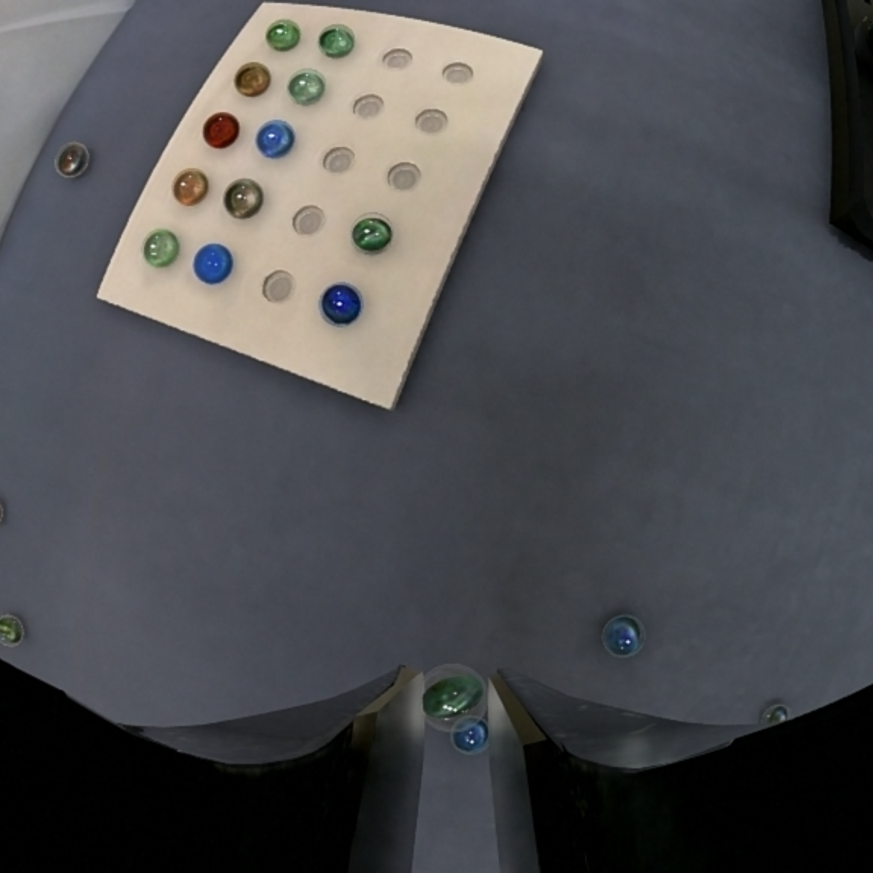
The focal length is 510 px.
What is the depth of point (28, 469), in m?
0.16
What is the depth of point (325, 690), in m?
0.16
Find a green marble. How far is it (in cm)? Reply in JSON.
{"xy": [441, 691], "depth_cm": 8.9}
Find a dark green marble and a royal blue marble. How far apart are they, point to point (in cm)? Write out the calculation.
Dark green marble: pixel (373, 234), depth ~ 14.2 cm
Royal blue marble: pixel (338, 303), depth ~ 14.2 cm
Offset in the image plane ~ 2.4 cm
Depth offset = 14.2 - 14.2 = 0.0 cm
Straight-line distance = sqrt(offset in the image plane**2 + depth offset**2) = sqrt(2.4**2 + 0.0**2) = 2.4 cm
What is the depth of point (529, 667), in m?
0.16
